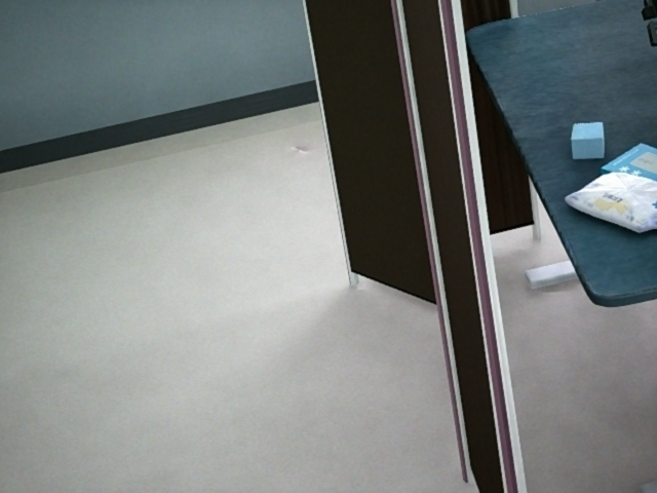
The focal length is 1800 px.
Estimate depth: the tissue packet seen at (609, 190).

3.99 metres

How far is the light blue cube seen at (582, 140) from where the picture was taken?

4.19 metres

How far away from the viewer does pixel (582, 134) sit?

4.21 metres

How far does pixel (646, 217) lie from the point of view of this shot?

3.89 metres

What depth does the camera see pixel (638, 142) at?

4.24 metres

Which lies at the greater depth: pixel (410, 96) or pixel (337, 23)?

Pixel (337, 23)

